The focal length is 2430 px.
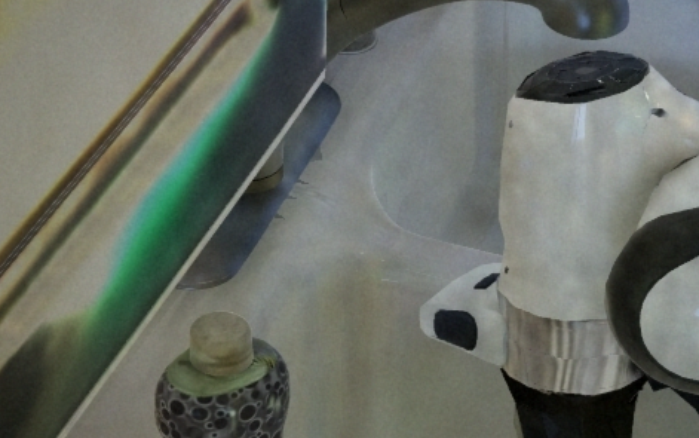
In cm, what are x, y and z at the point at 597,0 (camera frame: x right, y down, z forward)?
(15.4, -13.5, 150.8)

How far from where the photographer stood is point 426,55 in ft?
5.963

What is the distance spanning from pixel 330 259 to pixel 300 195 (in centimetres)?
5.6

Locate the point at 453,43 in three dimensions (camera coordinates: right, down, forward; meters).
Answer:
(0.080, -0.135, 1.877)

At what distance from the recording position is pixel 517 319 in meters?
1.331

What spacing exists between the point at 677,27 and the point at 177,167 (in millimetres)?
1250

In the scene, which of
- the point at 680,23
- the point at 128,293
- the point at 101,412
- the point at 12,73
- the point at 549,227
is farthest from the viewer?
the point at 680,23

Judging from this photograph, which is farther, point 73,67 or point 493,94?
point 493,94

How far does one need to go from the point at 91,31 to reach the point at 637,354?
628 mm

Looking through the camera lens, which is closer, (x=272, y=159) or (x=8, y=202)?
(x=8, y=202)

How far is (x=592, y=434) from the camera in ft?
4.451

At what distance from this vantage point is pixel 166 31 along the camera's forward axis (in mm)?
694

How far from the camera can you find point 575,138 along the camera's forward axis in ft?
4.163

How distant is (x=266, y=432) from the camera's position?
1170 millimetres

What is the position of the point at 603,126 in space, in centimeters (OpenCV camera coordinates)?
(13.2, -4.8, 126.6)

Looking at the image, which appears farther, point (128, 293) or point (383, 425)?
point (383, 425)

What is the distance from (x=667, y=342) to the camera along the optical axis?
1200mm

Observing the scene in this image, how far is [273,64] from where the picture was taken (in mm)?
793

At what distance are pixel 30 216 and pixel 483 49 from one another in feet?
4.408

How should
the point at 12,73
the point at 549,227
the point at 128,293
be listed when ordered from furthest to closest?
the point at 549,227
the point at 128,293
the point at 12,73

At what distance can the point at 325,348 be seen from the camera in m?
1.643

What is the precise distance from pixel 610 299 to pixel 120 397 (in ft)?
1.201

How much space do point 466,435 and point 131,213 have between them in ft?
3.276
